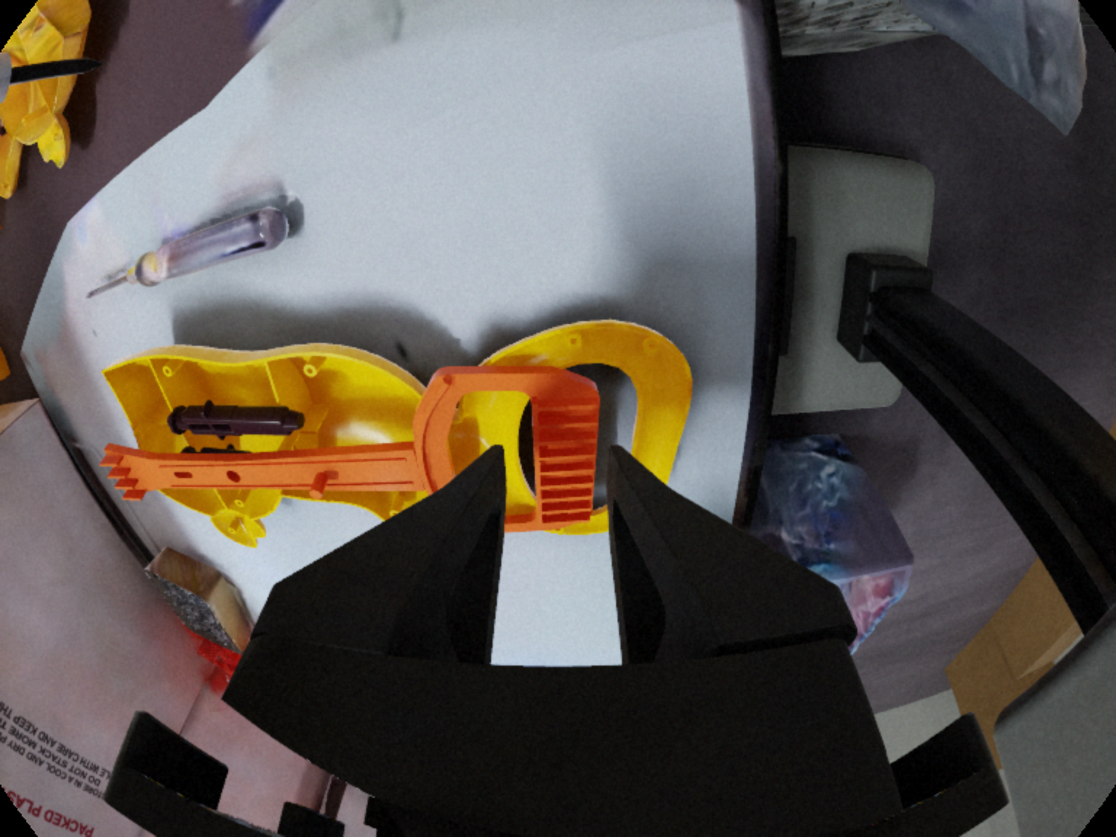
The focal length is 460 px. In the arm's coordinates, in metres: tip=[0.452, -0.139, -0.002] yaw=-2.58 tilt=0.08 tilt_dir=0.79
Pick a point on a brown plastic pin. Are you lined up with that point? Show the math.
Brown plastic pin: pixel (266, 417)
Going straight down, the gripper lands at: (560, 431)
Gap right in the image ≈ -0.093 m
Gap up in the image ≈ 0.006 m
Image right, in the arm's axes = (cos(yaw), sin(yaw)) = (cos(-2.58), sin(-2.58)) = (-0.846, -0.533)
Image up, in the arm's axes = (-sin(yaw), cos(yaw)) = (0.533, -0.846)
Move = gap right · image right + gap up · image up = -0.093 · (-0.846, -0.533) + 0.006 · (0.533, -0.846) = (0.082, 0.044) m
Target = tip + move = (0.452, -0.139) + (0.082, 0.044) = (0.534, -0.095) m
Distance to move = √(0.082² + 0.044²) = 0.093 m
Lined up (within 0.02 m)? 0.093 ≥ 0.02, so no
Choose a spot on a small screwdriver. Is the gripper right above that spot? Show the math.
Small screwdriver: pixel (237, 230)
Going straight down, the gripper lands at: (560, 431)
Gap right in the image ≈ -0.099 m
Gap up in the image ≈ 0.065 m
Image right, in the arm's axes = (cos(yaw), sin(yaw)) = (cos(-2.58), sin(-2.58)) = (-0.846, -0.533)
Image up, in the arm's axes = (-sin(yaw), cos(yaw)) = (0.533, -0.846)
Move = gap right · image right + gap up · image up = -0.099 · (-0.846, -0.533) + 0.065 · (0.533, -0.846) = (0.118, -0.002) m
Target = tip + move = (0.452, -0.139) + (0.118, -0.002) = (0.570, -0.141) m
Distance to move = √(0.118² + (-0.002)²) = 0.118 m
Lined up (within 0.02 m)? 0.118 ≥ 0.02, so no
